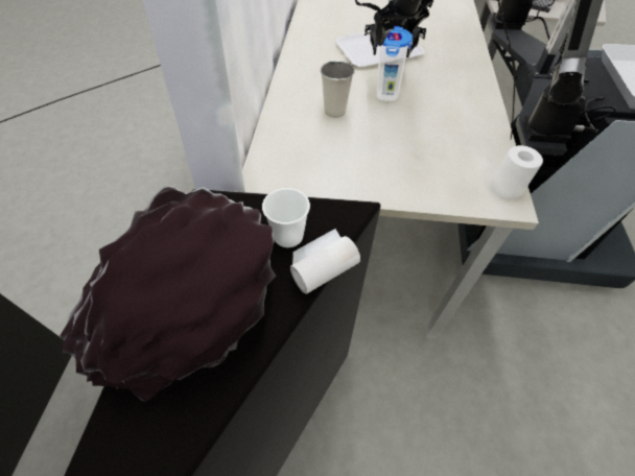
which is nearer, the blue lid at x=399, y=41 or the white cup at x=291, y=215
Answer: the white cup
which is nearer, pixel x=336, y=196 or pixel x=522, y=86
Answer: pixel x=336, y=196
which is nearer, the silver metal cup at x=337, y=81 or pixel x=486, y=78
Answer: the silver metal cup at x=337, y=81
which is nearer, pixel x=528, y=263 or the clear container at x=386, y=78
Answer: the clear container at x=386, y=78
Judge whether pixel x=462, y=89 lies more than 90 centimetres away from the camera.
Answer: yes
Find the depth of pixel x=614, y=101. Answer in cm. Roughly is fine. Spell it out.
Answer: one hundred seven centimetres
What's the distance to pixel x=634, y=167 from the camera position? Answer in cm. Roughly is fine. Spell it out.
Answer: one hundred thirteen centimetres
